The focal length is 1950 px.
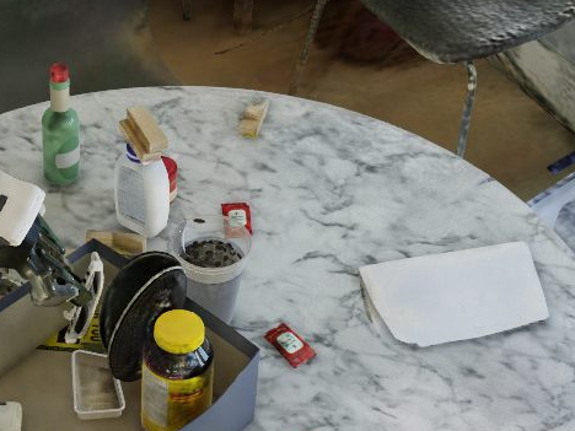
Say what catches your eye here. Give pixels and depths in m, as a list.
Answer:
- white paper (401, 311): 2.411 m
- white bottle (152, 184): 2.427 m

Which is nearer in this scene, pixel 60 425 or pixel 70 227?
pixel 60 425

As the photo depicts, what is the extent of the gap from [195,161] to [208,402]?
1.637 ft

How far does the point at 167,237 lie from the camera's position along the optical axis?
249.4 centimetres

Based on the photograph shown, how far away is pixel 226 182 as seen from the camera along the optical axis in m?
2.582

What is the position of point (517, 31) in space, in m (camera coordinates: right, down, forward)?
(0.397, -0.318, 3.358)

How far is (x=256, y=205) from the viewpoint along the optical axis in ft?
8.369

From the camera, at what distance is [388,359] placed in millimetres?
2355

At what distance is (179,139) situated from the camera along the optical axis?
8.674 feet

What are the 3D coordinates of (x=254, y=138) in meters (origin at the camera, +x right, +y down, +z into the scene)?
(-0.044, -0.106, 2.655)

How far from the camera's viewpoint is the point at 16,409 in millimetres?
2186

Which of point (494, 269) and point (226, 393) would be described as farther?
point (494, 269)

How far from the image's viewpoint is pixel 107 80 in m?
3.241

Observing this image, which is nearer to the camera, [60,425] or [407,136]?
[60,425]

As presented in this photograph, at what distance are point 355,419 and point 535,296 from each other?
0.312 m

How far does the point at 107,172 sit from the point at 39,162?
0.092 m

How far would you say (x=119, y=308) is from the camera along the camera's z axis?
89.85 inches

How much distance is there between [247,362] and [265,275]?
252 millimetres
